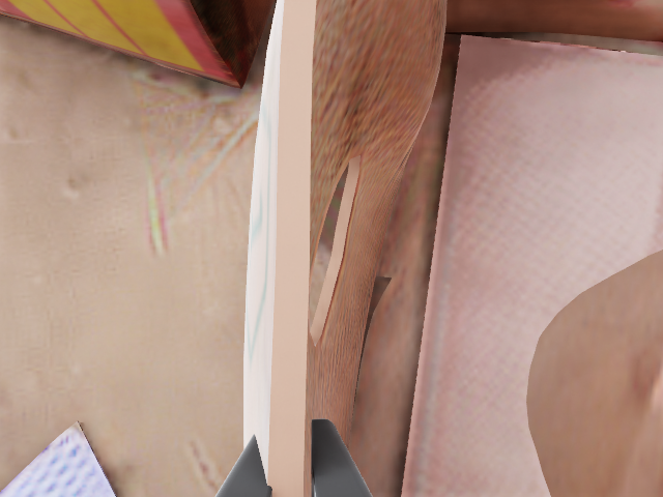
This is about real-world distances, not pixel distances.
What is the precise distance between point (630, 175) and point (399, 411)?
159 millimetres

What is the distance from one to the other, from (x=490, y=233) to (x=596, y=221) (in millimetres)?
50

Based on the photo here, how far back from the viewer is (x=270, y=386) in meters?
0.085

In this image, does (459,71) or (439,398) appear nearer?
(439,398)

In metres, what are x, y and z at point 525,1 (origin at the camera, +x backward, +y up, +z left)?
(-0.331, 0.122, -0.096)

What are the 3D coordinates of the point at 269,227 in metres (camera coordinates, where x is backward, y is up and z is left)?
(-0.095, 0.003, 0.009)

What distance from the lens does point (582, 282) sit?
318mm

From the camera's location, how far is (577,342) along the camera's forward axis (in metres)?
0.312

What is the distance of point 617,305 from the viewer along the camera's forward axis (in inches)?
12.34

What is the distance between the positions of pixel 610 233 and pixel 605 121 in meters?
0.055

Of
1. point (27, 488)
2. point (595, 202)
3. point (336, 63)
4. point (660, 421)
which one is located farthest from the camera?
point (27, 488)

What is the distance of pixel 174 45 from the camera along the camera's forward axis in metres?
0.339

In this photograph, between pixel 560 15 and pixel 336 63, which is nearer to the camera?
pixel 336 63

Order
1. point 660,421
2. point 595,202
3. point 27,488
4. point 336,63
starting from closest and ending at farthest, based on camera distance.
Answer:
1. point 336,63
2. point 660,421
3. point 595,202
4. point 27,488

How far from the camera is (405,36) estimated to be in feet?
0.747

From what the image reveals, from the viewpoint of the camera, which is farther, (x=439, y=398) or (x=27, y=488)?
(x=27, y=488)

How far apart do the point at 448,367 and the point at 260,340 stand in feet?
0.762

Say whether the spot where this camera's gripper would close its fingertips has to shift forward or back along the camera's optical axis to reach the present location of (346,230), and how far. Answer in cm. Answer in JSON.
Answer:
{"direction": "forward", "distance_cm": 15.0}

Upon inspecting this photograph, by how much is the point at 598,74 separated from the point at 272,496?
309mm

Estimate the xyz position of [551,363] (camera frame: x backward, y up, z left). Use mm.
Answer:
(-312, -54, -102)

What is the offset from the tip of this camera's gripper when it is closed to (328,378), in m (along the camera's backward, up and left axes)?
(-0.153, -0.018, -0.005)

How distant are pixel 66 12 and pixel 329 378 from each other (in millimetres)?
229

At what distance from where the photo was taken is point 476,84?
0.336 meters

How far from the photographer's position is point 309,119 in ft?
0.300

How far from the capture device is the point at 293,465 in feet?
0.275

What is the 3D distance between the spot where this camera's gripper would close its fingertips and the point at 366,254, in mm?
201

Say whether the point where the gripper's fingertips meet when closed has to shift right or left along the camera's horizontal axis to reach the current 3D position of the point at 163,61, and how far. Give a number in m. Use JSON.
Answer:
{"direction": "left", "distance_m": 0.088}
